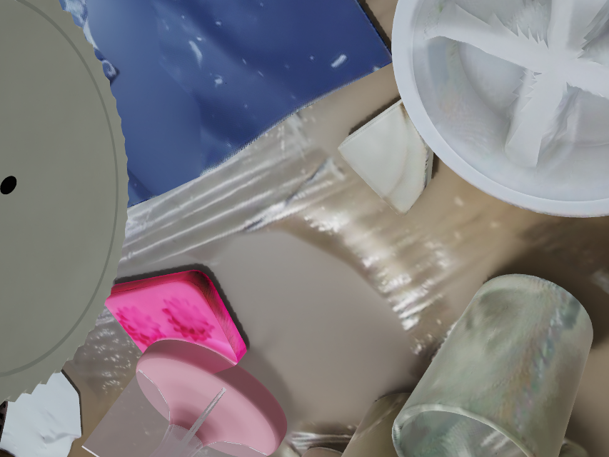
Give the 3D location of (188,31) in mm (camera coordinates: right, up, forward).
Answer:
(-44, 75, 320)

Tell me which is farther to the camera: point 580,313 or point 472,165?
point 580,313

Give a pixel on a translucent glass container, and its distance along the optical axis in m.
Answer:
(512, 363), 0.277 m

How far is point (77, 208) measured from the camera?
0.614 ft

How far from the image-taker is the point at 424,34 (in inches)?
8.97

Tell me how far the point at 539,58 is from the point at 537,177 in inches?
1.47

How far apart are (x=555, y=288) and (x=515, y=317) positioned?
0.076 feet

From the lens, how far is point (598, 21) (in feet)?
0.684

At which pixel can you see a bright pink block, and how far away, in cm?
[170,303], 43.5 cm

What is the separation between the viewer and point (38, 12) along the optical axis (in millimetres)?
175

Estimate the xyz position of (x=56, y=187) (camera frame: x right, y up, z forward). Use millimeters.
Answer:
(-53, 9, 180)

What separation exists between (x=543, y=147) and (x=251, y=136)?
134 mm

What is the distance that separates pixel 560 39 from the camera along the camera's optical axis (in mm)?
214

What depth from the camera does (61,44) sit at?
0.181 m

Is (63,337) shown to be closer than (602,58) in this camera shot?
Yes

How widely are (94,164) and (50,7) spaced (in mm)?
36

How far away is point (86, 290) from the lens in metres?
0.191

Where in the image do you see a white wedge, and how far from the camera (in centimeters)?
[372,147], 30.1 centimeters

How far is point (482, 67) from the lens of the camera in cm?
24.3

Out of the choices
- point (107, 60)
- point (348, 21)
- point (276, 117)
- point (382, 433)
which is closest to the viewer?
point (348, 21)
